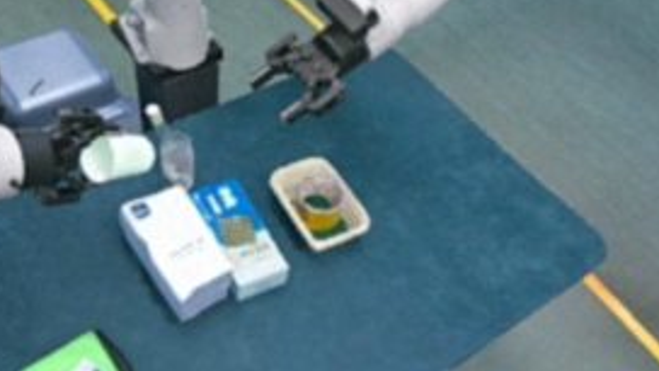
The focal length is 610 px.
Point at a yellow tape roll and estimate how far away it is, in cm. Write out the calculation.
Position in the image: (316, 221)
Endpoints: (295, 194), (341, 210)
Span in pixels = sqrt((341 - 295)^2 + (210 - 194)^2) = 49 px
True span: about 9.0 cm
Depth = focal length * true span / span in pixels = 610 * 9.0 / 49 = 112.0 cm
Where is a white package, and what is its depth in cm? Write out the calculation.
Position in the image: (182, 243)
Endpoints: (145, 198), (213, 302)
Span in pixels = sqrt((213 - 145)^2 + (302 - 198)^2) = 124 px
True span: about 20.8 cm
Depth = focal length * true span / span in pixels = 610 * 20.8 / 124 = 102.3 cm
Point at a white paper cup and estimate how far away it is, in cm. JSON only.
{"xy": [100, 163], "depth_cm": 88.9}
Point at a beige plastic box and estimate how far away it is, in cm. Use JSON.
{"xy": [289, 178], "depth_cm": 115.2}
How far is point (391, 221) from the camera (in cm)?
117.8
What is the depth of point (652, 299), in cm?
208.8
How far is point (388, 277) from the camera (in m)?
1.106
